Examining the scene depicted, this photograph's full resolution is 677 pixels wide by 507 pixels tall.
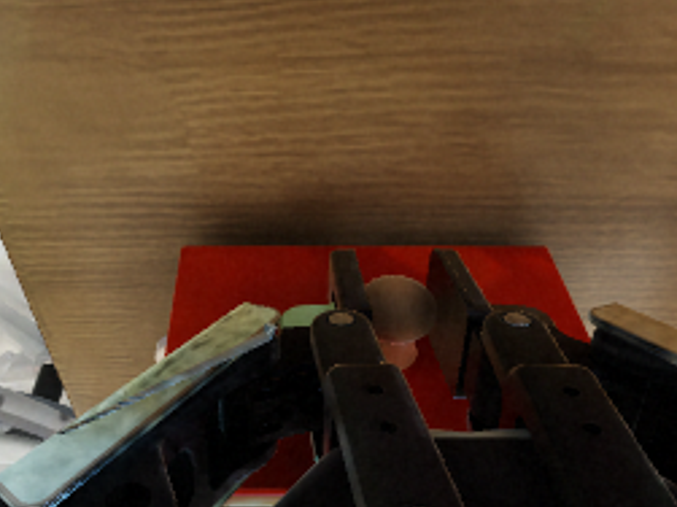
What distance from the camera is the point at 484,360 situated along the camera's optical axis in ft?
0.423

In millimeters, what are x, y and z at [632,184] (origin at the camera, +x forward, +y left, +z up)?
(212, -89, 20)

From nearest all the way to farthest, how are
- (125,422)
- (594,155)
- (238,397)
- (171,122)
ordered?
(125,422) < (238,397) < (171,122) < (594,155)

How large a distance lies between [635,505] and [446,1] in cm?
13.1

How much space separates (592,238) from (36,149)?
0.179m

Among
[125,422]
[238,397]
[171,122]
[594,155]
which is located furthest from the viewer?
[594,155]

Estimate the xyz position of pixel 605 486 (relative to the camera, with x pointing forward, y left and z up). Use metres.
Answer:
(0.079, -0.032, -0.029)

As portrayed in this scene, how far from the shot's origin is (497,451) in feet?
0.308

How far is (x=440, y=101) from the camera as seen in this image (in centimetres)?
18.7

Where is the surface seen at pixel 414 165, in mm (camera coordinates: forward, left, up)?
(200, -22, 25)

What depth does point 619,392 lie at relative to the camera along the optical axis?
122 mm

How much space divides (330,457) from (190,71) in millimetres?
120

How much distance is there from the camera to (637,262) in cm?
23.4

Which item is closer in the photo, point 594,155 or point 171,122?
point 171,122

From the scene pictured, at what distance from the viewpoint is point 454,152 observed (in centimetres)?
19.8

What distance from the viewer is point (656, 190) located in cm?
21.4

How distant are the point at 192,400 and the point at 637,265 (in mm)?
186

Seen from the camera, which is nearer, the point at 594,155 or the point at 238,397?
the point at 238,397

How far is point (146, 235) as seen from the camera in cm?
20.8

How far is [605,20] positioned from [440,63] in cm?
4.1

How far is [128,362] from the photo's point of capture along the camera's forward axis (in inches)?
9.75

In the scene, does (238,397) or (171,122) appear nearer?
(238,397)

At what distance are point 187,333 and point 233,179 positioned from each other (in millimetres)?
52
